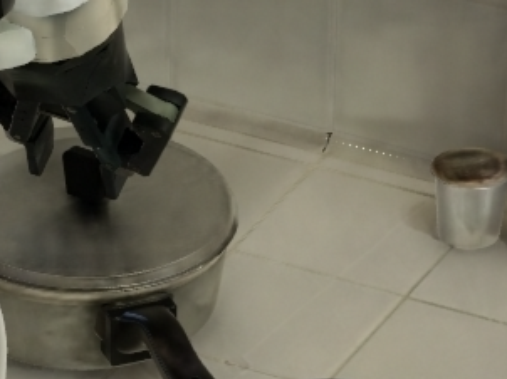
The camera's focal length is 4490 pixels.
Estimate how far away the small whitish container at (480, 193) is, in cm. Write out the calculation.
True span ≈ 6.1 cm
Edges: (472, 147), (472, 249)
Span in the image = 249 - 147 = 102 px
Depth = focal length · true span / span in the image = 4490 · 6.1 / 102 = 268.5 cm
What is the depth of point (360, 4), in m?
2.673
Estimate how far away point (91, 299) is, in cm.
248.4
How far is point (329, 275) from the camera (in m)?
2.610
